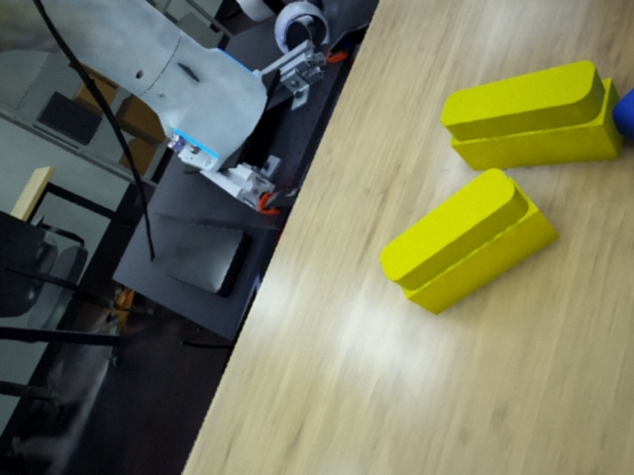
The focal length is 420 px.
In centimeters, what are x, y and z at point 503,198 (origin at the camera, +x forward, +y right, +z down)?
(23.4, 10.3, -2.2)

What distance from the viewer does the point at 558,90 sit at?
0.781 feet

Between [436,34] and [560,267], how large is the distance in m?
0.287

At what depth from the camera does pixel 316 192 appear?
1.523ft

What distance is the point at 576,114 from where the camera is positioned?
0.774ft

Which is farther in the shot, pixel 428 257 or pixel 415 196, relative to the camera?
pixel 415 196

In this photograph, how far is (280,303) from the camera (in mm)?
428

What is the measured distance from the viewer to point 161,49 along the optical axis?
0.538m

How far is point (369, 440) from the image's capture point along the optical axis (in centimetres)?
29.7

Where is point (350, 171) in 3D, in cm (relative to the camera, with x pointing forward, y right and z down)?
(43.8, 3.4, -6.8)

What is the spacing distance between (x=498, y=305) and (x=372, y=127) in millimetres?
239

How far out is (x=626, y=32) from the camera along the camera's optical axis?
0.945 ft

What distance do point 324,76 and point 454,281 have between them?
0.464 m

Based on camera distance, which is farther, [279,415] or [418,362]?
[279,415]

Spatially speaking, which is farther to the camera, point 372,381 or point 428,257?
point 372,381

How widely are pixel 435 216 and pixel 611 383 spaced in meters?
0.125

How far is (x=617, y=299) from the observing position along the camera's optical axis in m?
0.228
